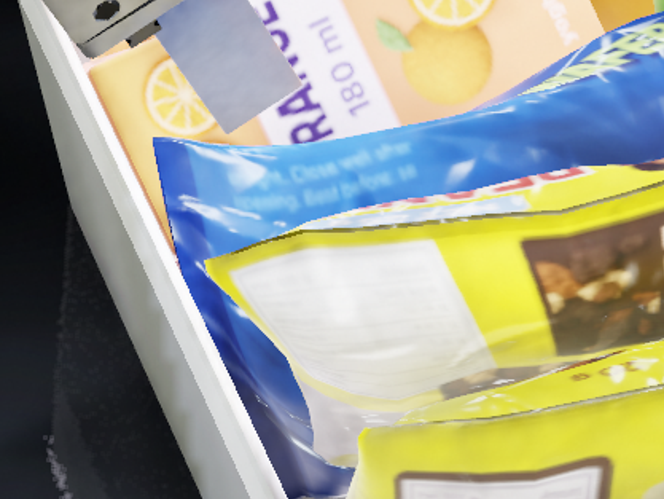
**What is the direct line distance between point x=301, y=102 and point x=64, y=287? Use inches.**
3.3 in

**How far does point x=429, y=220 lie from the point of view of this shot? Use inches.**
23.9 in

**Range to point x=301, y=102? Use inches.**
29.6 in

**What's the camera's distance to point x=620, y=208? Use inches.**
24.2 in

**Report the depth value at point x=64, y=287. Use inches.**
31.3 in

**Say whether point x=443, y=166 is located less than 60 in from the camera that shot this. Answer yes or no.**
yes

